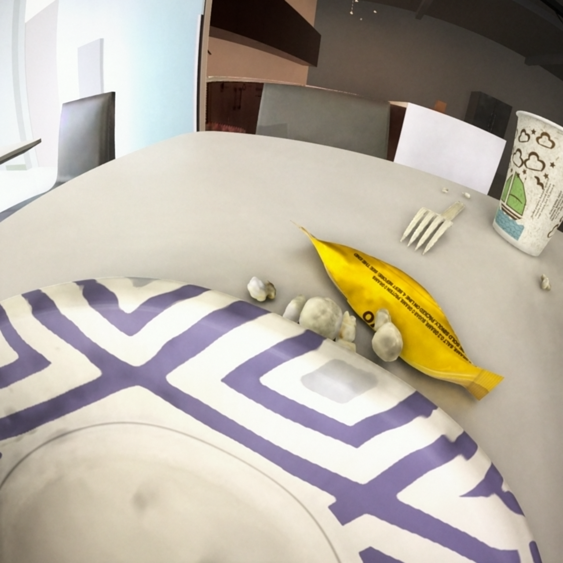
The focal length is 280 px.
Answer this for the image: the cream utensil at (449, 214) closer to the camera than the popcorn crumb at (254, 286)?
nope
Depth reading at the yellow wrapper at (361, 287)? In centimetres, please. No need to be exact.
11 cm
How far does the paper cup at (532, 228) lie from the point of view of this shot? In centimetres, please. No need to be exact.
16 cm
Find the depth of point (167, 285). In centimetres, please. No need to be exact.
6 cm
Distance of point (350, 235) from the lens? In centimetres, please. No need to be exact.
15 cm
